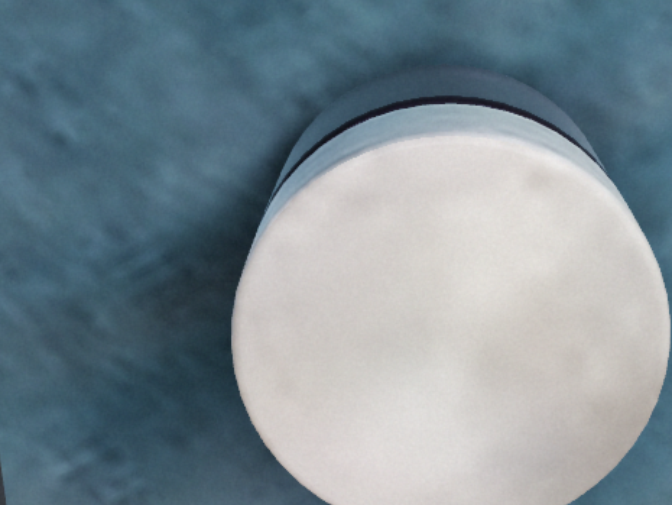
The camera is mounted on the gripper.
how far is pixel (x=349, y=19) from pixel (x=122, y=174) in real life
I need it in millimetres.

32 millimetres

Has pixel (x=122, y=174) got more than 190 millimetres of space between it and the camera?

no

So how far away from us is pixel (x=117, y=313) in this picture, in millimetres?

150 millimetres

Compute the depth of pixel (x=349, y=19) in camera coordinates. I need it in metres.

0.136 metres

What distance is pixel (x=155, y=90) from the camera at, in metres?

0.140 metres

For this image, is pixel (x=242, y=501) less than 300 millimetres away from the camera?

yes

